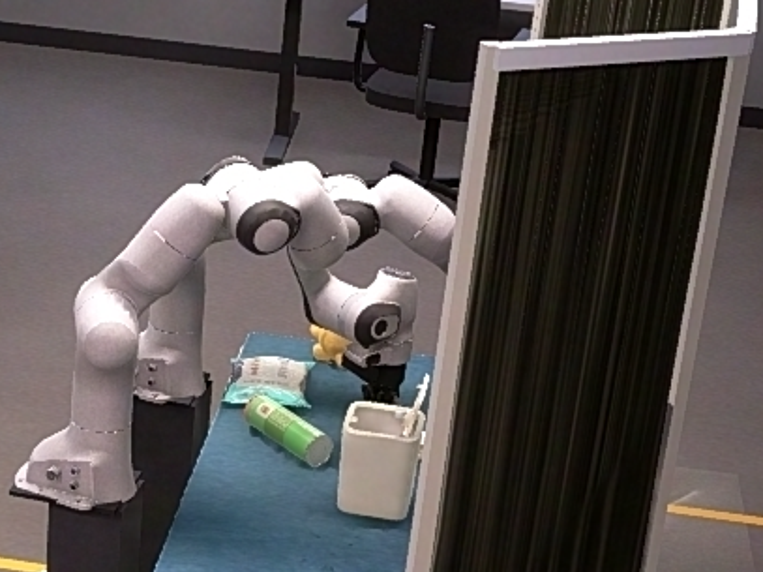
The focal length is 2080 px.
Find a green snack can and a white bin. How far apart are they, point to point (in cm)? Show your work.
Green snack can: at (299, 439), depth ≈ 400.0 cm
White bin: at (379, 481), depth ≈ 380.1 cm
Offset across the image ≈ 16.1 cm
Depth offset = 400.0 - 380.1 = 19.9 cm
Straight-line distance = √(offset across the image² + depth offset²) = √(16.1² + 19.9²) = 25.6 cm
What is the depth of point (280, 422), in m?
4.049
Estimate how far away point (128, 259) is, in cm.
363.5
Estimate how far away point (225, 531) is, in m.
3.743
